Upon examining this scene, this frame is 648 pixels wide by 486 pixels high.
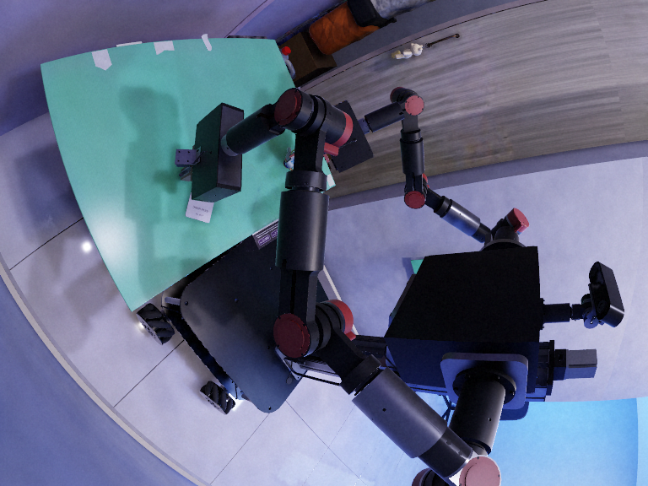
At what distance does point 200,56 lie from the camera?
57.8 centimetres

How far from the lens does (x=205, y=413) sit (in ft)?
3.575

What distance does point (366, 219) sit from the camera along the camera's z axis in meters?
1.311

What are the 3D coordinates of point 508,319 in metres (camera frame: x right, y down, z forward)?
(0.326, 0.135, 0.456)

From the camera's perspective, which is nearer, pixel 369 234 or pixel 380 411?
pixel 380 411

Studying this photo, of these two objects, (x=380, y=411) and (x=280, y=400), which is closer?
(x=380, y=411)

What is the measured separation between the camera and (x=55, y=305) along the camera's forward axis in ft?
2.339

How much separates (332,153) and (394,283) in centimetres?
112.3

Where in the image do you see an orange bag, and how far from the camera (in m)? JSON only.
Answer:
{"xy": [337, 21], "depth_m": 1.125}

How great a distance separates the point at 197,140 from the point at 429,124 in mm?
950

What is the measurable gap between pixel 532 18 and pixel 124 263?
52.88 inches

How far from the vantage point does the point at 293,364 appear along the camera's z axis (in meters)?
1.089

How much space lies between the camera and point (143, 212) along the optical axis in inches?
18.72

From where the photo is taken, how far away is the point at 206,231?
22.48 inches

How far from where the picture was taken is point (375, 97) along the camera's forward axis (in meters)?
1.154

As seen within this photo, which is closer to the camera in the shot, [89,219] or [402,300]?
[89,219]

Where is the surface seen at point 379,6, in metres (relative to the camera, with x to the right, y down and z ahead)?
(0.237, -1.013, 1.005)

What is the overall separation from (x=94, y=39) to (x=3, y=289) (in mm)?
731
